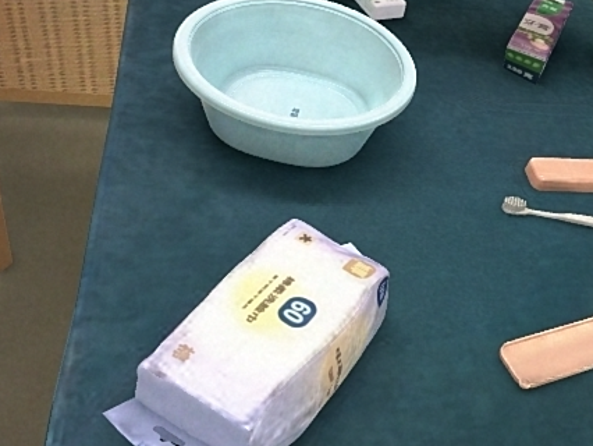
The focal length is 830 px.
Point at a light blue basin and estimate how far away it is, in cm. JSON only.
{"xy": [301, 109], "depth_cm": 96.4}
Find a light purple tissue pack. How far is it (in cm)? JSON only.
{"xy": [316, 333], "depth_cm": 64.2}
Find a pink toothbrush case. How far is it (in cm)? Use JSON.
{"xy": [546, 179], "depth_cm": 95.0}
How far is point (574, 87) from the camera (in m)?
1.133
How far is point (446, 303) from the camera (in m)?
0.804
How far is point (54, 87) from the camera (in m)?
1.946
